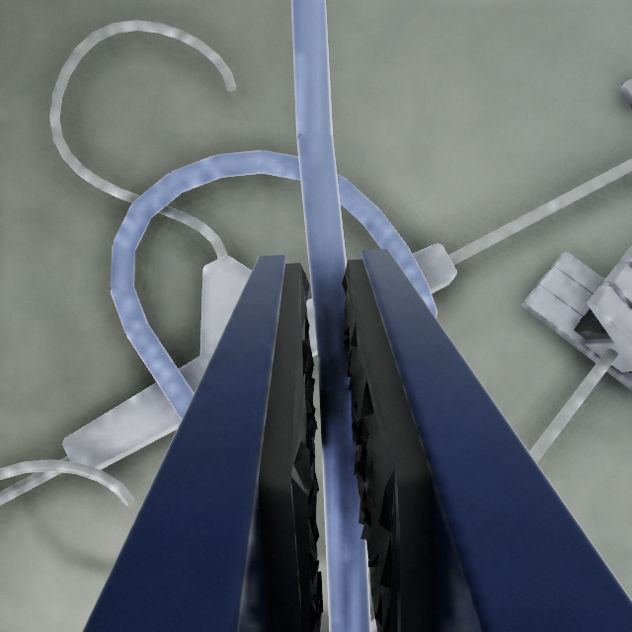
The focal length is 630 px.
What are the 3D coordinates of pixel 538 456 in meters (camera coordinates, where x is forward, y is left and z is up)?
(0.142, -0.050, -0.032)

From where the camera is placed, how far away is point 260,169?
14.7 centimetres

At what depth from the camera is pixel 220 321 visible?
145 mm

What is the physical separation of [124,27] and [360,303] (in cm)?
12.4

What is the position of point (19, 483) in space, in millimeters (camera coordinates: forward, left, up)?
(143, 67, -38)

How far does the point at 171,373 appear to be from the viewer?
13.7cm

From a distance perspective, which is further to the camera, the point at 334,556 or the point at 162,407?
the point at 162,407

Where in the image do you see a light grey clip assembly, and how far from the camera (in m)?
(568, 290), 0.159 m

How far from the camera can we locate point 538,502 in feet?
0.109

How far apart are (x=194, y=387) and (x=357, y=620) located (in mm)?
74

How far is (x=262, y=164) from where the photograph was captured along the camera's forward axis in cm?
14.6

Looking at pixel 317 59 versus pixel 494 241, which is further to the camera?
pixel 494 241

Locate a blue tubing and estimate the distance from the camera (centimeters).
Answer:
(135, 336), 13.9 centimeters

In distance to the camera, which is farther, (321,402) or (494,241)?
(494,241)

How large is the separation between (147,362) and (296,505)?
105 mm

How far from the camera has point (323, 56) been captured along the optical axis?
0.095 meters

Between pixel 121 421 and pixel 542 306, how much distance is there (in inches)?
4.11

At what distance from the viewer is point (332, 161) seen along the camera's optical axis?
9.2 centimetres

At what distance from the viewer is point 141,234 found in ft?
0.476
